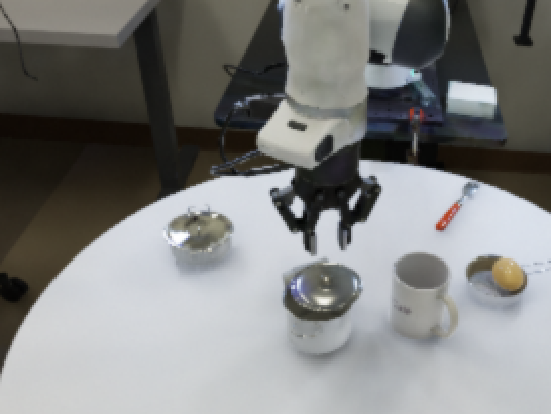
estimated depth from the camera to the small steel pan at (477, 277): 3.1 ft
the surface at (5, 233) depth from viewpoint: 7.6 ft
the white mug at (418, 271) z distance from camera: 2.8 ft
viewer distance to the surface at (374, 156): 4.5 ft
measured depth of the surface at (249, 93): 4.6 ft
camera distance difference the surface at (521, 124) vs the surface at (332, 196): 5.5 ft
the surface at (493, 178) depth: 8.2 ft
